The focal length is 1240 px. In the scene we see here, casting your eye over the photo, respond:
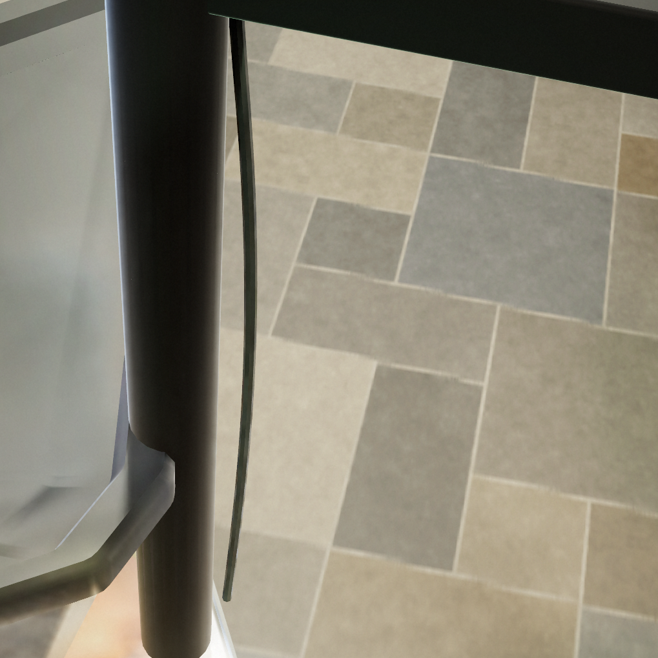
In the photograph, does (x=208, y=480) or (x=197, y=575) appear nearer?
(x=208, y=480)

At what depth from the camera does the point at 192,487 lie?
48.6 cm

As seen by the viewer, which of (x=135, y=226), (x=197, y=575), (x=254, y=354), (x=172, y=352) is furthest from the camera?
(x=197, y=575)

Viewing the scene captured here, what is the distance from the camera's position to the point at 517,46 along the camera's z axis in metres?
0.317

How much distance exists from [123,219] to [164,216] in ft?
0.060

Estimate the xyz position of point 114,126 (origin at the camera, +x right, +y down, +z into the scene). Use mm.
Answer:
(-63, -59, 363)

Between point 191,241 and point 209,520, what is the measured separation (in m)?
0.167

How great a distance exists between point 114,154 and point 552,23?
5.45 inches

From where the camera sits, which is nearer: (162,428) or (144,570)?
(162,428)

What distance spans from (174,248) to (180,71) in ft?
0.220

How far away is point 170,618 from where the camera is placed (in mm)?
558

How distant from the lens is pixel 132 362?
17.20 inches

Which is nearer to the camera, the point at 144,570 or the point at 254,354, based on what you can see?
the point at 254,354

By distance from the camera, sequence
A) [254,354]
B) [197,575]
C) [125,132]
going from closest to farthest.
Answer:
[125,132] < [254,354] < [197,575]

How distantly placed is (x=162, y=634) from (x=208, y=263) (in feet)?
0.777

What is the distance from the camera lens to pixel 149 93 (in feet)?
1.126

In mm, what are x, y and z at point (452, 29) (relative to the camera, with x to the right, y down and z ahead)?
(32, -77, 317)

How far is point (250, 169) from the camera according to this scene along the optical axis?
391mm

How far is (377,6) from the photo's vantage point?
0.317 m

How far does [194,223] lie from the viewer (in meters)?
0.382

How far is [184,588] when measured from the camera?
540 millimetres

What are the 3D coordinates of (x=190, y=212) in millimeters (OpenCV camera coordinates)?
(-42, -36, 378)
